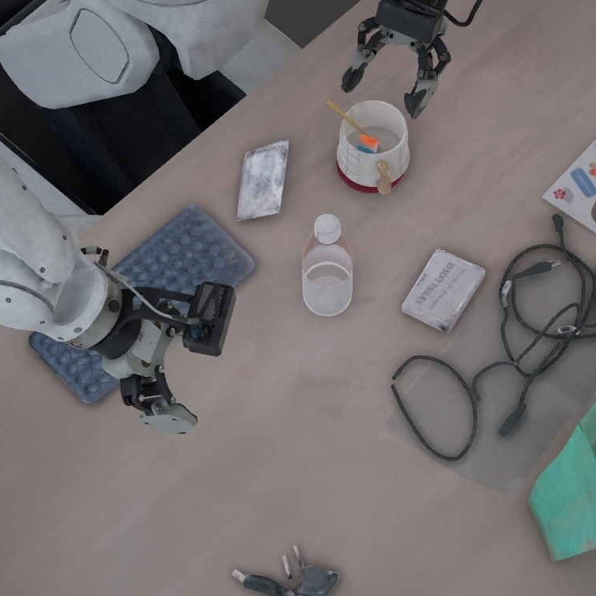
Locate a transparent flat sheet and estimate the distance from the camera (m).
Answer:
[479,438], 1.971 m

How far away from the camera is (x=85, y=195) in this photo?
2799 mm

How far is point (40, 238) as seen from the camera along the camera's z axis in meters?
1.595

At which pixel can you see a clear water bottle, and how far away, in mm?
(323, 260), 1948 mm

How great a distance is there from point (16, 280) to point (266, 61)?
3.815 feet

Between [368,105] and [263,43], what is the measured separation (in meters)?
0.647

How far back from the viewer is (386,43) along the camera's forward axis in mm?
1992

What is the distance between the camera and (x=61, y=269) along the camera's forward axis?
1.610 m

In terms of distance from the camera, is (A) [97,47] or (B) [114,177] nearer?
(A) [97,47]

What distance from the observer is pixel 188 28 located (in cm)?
209.5

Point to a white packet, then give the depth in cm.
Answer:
(444, 273), 206.5 cm

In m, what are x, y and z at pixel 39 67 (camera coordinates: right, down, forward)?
(-0.365, -0.324, 2.450)

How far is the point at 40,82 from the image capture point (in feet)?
8.178

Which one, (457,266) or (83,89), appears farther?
(83,89)

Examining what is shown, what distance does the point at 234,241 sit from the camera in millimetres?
2098

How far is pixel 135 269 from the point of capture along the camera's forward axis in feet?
6.817

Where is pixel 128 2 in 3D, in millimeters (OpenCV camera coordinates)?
(-202, -353, 2080)

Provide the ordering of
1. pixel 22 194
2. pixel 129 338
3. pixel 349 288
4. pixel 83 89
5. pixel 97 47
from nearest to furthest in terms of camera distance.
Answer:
pixel 22 194 → pixel 129 338 → pixel 349 288 → pixel 97 47 → pixel 83 89

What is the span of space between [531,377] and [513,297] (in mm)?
109

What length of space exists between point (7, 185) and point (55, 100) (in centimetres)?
94.1
